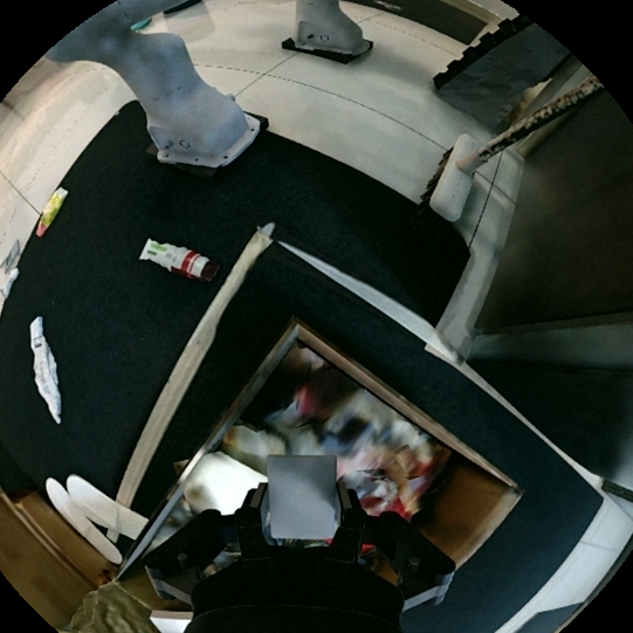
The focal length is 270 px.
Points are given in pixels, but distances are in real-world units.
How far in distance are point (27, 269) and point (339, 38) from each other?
100.0 centimetres

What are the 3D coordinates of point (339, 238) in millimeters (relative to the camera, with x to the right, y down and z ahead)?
(38, -126, 416)

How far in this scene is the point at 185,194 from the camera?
419 millimetres

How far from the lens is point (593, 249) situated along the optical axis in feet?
0.57

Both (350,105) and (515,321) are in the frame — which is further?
(350,105)

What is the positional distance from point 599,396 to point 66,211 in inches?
38.30

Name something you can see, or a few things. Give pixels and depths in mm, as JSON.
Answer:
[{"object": "broom", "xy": [453, 176], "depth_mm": 334}, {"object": "white slipper", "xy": [78, 486], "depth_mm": 334}, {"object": "crumpled white wrapper", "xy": [46, 378], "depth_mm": 348}]

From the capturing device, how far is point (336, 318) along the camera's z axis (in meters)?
0.40

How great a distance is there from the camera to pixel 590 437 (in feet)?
0.64

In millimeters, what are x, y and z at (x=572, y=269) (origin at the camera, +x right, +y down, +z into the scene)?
(294, -61, 204)

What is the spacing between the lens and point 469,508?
23.0 cm

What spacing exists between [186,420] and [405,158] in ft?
2.03

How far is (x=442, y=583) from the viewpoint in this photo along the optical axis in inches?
2.37

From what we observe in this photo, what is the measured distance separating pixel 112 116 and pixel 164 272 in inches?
23.52

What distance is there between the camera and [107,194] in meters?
0.42

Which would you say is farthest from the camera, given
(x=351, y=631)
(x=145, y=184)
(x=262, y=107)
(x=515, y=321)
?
(x=262, y=107)

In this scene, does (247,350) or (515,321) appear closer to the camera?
(515,321)

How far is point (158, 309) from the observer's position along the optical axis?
39.3cm
